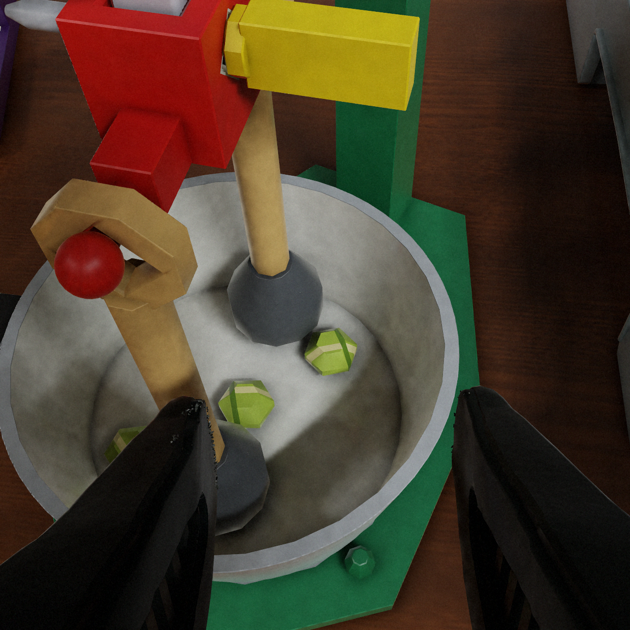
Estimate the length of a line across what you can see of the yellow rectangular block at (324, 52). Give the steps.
Actual span ~ 3.3 cm
Edges: (224, 40), (415, 64)
Span in pixels = sqrt((415 - 224)**2 + (64 - 40)**2) = 193 px
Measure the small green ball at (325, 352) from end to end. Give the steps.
Actual span ~ 1.9 cm
Edges: (304, 356), (356, 347)
Span in pixels = sqrt((356 - 304)**2 + (356 - 347)**2) = 53 px
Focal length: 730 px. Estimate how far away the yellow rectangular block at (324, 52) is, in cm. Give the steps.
Depth = focal length * actual span / span in pixels = 730 * 3.3 / 193 = 12.5 cm
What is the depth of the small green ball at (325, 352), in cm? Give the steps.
Depth = focal length * actual span / span in pixels = 730 * 1.9 / 53 = 26.2 cm
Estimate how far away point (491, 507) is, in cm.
7.7
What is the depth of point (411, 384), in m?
0.247
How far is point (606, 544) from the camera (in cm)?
6.0
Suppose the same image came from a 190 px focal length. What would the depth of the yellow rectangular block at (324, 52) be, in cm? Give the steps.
Depth = focal length * actual span / span in pixels = 190 * 3.3 / 193 = 3.2 cm
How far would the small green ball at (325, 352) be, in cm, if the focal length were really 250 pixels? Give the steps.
Depth = focal length * actual span / span in pixels = 250 * 1.9 / 53 = 9.0 cm
